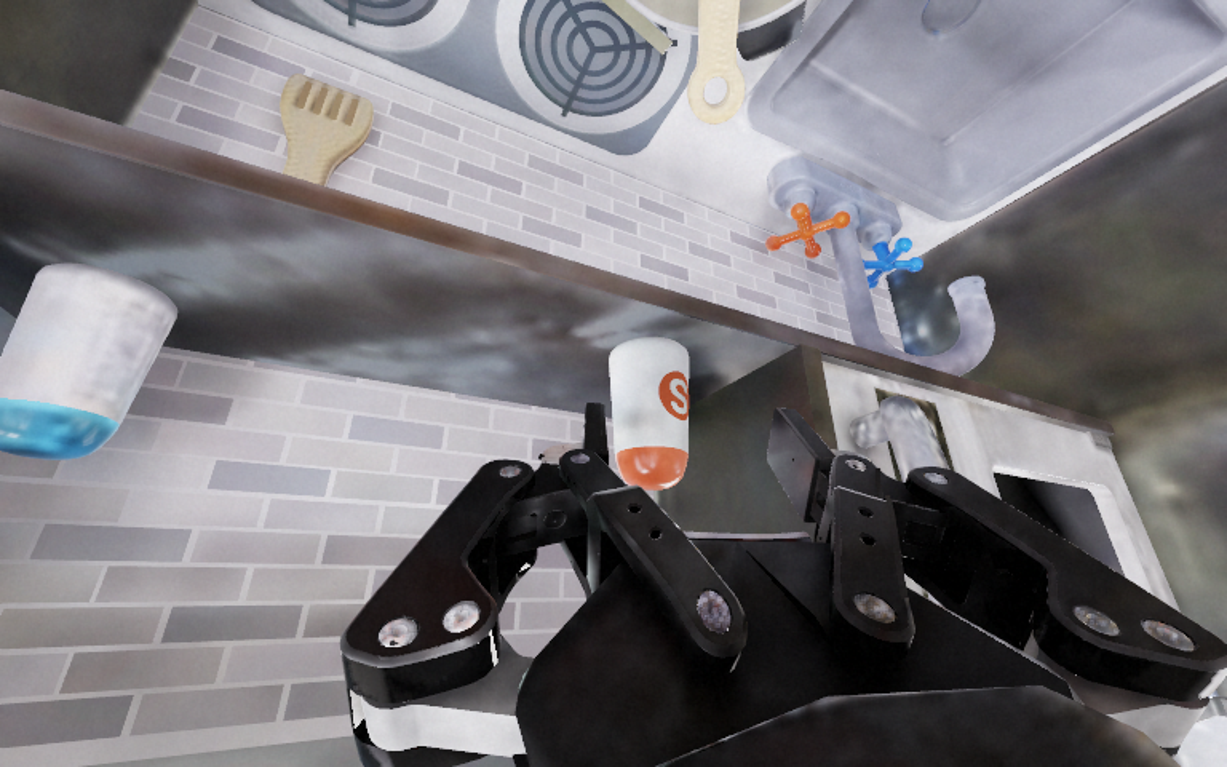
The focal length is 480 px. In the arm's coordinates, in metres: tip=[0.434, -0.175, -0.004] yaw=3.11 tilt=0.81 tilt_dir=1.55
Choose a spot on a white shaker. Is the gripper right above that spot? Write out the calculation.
White shaker: at (663, 400)
Where the gripper would land: (679, 327)
Error right in the picture ~ -0.006 m
Error up in the picture ~ -0.007 m
Picture right, in the arm's axes = (cos(yaw), sin(yaw)) = (cos(3.11), sin(3.11)) = (-1.000, 0.032)
Picture up, in the arm's axes = (-sin(yaw), cos(yaw)) = (-0.032, -1.000)
Move = error right * picture right + error up * picture up = -0.006 * (-1.000, 0.032) + (-0.007) * (-0.032, -1.000) = (0.006, 0.007) m
Goal = tip + move = (0.434, -0.175) + (0.006, 0.007) = (0.440, -0.168) m
Length of the move = sqrt(0.006**2 + 0.007**2) = 0.009 m
Lined up (within 0.02 m)? 0.009 < 0.02, so yes
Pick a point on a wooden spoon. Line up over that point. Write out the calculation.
Wooden spoon: at (719, 29)
Where the gripper would land: (679, 327)
Error right in the picture ~ 0.021 m
Error up in the picture ~ 0.030 m
Picture right, in the arm's axes = (cos(yaw), sin(yaw)) = (cos(3.11), sin(3.11)) = (-1.000, 0.032)
Picture up, in the arm's axes = (-sin(yaw), cos(yaw)) = (-0.032, -1.000)
Move = error right * picture right + error up * picture up = 0.021 * (-1.000, 0.032) + 0.030 * (-0.032, -1.000) = (-0.022, -0.029) m
Goal = tip + move = (0.434, -0.175) + (-0.022, -0.029) = (0.412, -0.204) m
Length of the move = sqrt((-0.022)**2 + (-0.029)**2) = 0.036 m
Lined up before moving (within 0.02 m)? 0.036 >= 0.02, so no
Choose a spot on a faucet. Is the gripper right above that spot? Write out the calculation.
Faucet: at (865, 313)
Where the gripper would land: (679, 327)
Error right in the picture ~ 0.161 m
Error up in the picture ~ -0.126 m (as if seen from straight overhead; perspective puts the point's pixel above the landing spot)
Picture right, in the arm's axes = (cos(yaw), sin(yaw)) = (cos(3.11), sin(3.11)) = (-1.000, 0.032)
Picture up, in the arm's axes = (-sin(yaw), cos(yaw)) = (-0.032, -1.000)
Move = error right * picture right + error up * picture up = 0.161 * (-1.000, 0.032) + (-0.126) * (-0.032, -1.000) = (-0.157, 0.131) m
Goal = tip + move = (0.434, -0.175) + (-0.157, 0.131) = (0.277, -0.044) m
Length of the move = sqrt((-0.157)**2 + 0.131**2) = 0.204 m
Lined up (within 0.02 m)? 0.204 >= 0.02, so no
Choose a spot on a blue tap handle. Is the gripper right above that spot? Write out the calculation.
Blue tap handle: at (885, 256)
Where the gripper would land: (679, 327)
Error right in the picture ~ 0.204 m
Error up in the picture ~ -0.147 m (as if seen from straight overhead; perspective puts the point's pixel above the landing spot)
Picture right, in the arm's axes = (cos(yaw), sin(yaw)) = (cos(3.11), sin(3.11)) = (-1.000, 0.032)
Picture up, in the arm's axes = (-sin(yaw), cos(yaw)) = (-0.032, -1.000)
Move = error right * picture right + error up * picture up = 0.204 * (-1.000, 0.032) + (-0.147) * (-0.032, -1.000) = (-0.199, 0.154) m
Goal = tip + move = (0.434, -0.175) + (-0.199, 0.154) = (0.235, -0.021) m
Length of the move = sqrt((-0.199)**2 + 0.154**2) = 0.252 m
Lined up (within 0.02 m)? 0.252 >= 0.02, so no
